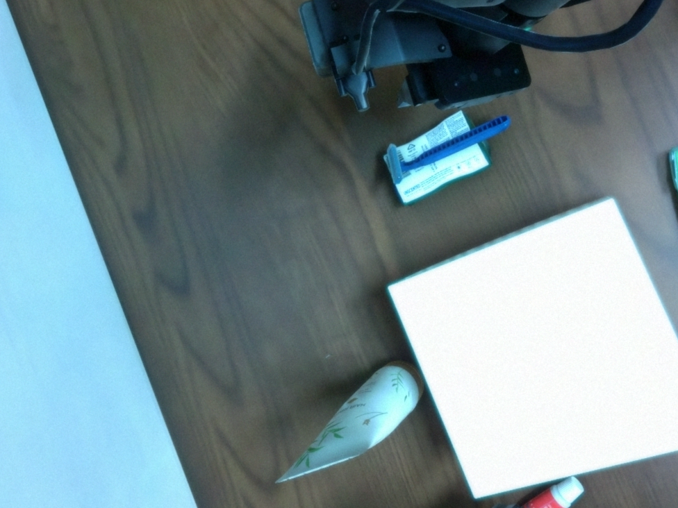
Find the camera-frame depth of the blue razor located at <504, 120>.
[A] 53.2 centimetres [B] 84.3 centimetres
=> [A] 53.2 centimetres
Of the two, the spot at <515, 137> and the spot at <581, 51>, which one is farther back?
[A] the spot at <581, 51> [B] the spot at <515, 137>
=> [B] the spot at <515, 137>
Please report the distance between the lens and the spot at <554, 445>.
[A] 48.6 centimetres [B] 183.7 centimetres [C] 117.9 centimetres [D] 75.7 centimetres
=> [A] 48.6 centimetres
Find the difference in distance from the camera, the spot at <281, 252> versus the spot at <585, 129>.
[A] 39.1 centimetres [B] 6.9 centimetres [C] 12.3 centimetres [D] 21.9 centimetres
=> [C] 12.3 centimetres
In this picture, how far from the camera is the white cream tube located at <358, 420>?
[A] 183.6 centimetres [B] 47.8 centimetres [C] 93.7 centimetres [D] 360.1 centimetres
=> [B] 47.8 centimetres
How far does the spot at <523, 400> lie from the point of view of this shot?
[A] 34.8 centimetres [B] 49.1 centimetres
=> [B] 49.1 centimetres
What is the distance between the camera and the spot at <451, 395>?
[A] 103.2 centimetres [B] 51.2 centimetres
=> [B] 51.2 centimetres
